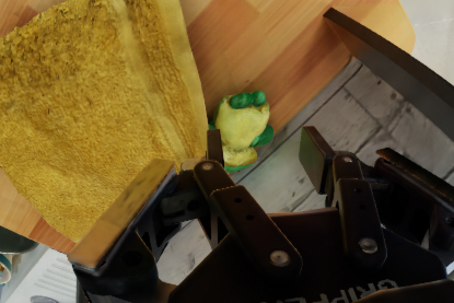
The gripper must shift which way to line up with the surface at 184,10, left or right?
Left
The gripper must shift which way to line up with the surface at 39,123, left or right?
Left
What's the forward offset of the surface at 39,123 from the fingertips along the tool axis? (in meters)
0.013 meters
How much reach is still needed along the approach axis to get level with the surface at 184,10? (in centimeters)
3.7 centimeters
